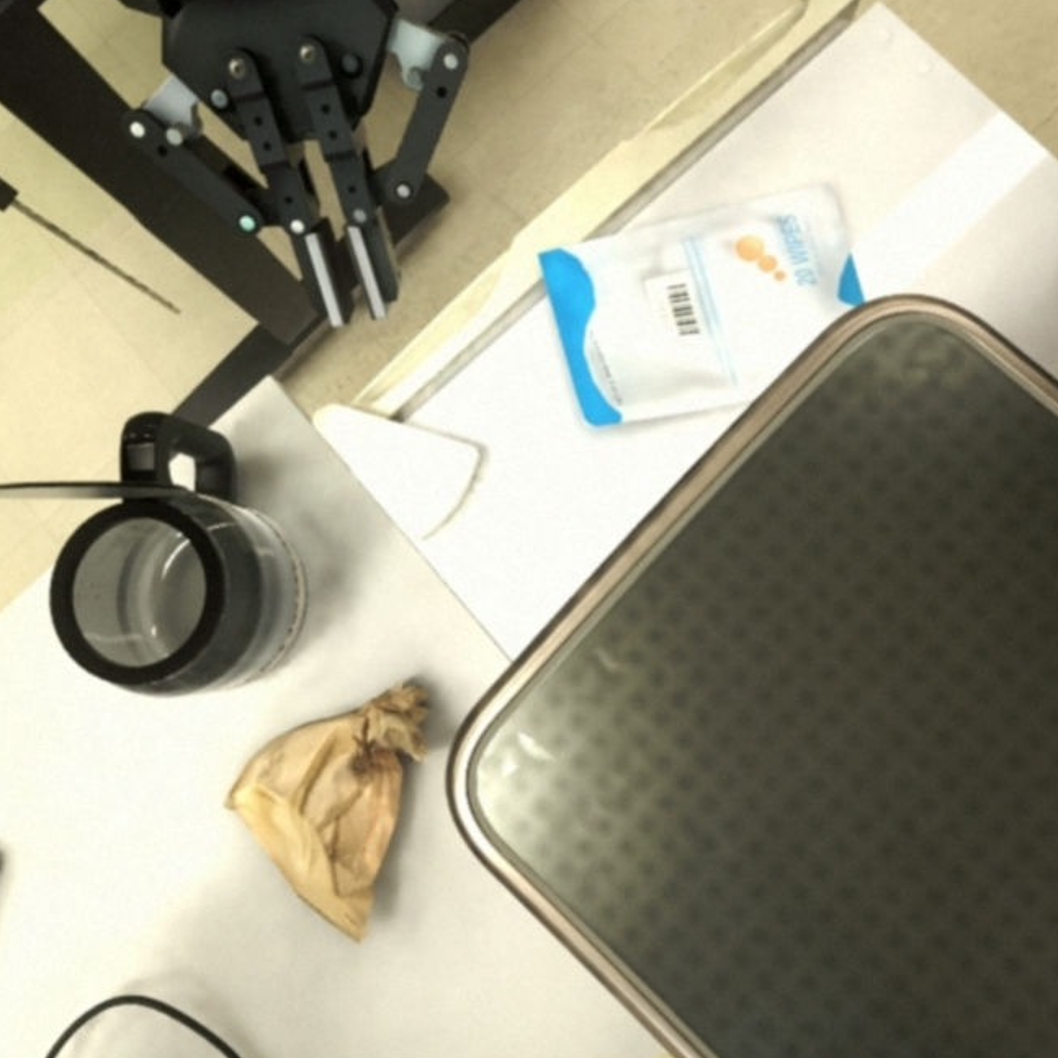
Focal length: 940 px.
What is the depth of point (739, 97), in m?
0.65
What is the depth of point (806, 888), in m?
0.24
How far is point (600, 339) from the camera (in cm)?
62.6
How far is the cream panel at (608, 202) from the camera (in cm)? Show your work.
Real span ~ 4.5 cm
Opposite edges: (584, 175), (626, 223)
Span in the image = sqrt((626 - 584)**2 + (223 - 175)**2) = 64 px
Depth = focal length * real span / span in the image = 940 * 4.5 / 64 = 66.1 cm
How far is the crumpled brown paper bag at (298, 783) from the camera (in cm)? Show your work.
Real span ~ 12.8 cm
Opposite edges: (245, 766), (397, 816)
Span in the image = sqrt((397 - 245)**2 + (816 - 766)**2) = 160 px
Depth = focal length * real span / span in the image = 940 * 12.8 / 160 = 75.2 cm
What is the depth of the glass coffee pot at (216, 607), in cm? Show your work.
Real span ~ 14.8 cm
Opposite edges: (52, 623), (238, 505)
Span in the image = sqrt((238 - 52)**2 + (623 - 505)**2) = 220 px
Depth = focal length * real span / span in the image = 940 * 14.8 / 220 = 63.2 cm
